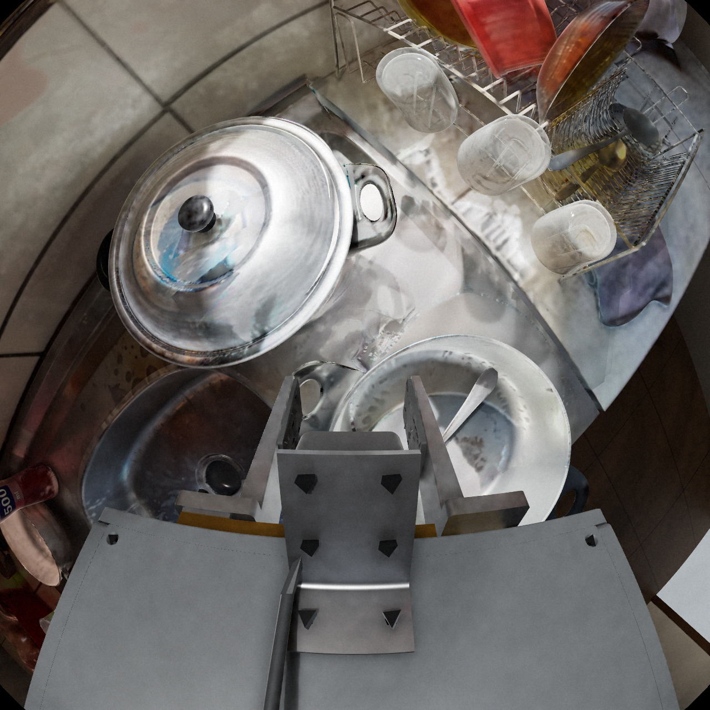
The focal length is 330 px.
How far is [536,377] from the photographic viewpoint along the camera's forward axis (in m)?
0.270

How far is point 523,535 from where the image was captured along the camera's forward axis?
0.241 feet

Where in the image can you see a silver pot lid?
(208,293)

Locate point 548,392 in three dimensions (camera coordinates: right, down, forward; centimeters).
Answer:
(17.6, 3.4, 26.7)

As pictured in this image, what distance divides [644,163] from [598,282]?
28.3cm

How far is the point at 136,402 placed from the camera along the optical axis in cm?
39.7

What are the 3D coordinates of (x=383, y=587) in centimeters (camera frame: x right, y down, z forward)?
(0.6, 5.3, 6.3)

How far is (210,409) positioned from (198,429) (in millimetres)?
45

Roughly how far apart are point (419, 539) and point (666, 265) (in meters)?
0.531

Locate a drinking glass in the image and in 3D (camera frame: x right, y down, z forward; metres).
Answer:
(505, 156), at (0.108, -0.143, 0.194)

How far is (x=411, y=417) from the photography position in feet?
0.467

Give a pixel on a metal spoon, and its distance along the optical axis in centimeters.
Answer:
(490, 382), 33.5 centimeters

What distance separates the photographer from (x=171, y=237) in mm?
224

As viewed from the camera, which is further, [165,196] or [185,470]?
[185,470]

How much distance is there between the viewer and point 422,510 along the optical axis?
362 millimetres

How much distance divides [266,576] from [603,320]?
44.9cm

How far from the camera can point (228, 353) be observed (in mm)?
233

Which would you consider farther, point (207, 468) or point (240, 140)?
point (207, 468)

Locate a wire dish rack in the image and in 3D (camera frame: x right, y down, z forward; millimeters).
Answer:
[599, 87], at (265, -289, 206)

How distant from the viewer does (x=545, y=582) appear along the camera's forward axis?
0.060 meters

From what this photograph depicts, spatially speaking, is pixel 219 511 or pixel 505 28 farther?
pixel 505 28
